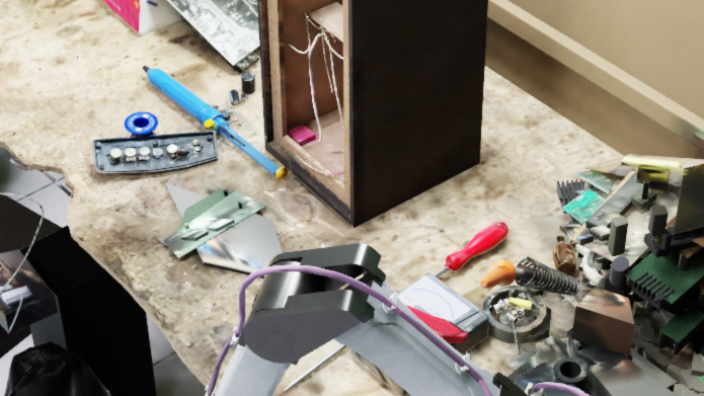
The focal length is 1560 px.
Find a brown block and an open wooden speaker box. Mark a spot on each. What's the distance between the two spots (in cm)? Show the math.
Brown block: at (614, 311), depth: about 187.6 cm
Open wooden speaker box: at (381, 99), depth: about 203.9 cm
Gap in the image plane: about 37.8 cm
Depth gap = 203.9 - 187.6 = 16.3 cm
Straight-line distance = sqrt(gap in the image plane^2 + depth gap^2) = sqrt(37.8^2 + 16.3^2) = 41.2 cm
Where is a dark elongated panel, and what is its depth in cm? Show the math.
Pixel: (151, 158)
Opposite edges: (94, 159), (217, 150)
Apparent size = sqrt((217 - 94)^2 + (159 - 150)^2) = 123 px
Physical size: about 17.6 cm
Depth = focal length * physical size / apparent size = 1560 * 17.6 / 123 = 223.2 cm
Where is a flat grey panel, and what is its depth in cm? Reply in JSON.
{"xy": [238, 246], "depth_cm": 210.5}
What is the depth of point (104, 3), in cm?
256.7
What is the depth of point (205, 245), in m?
2.106
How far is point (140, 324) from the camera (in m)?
2.771
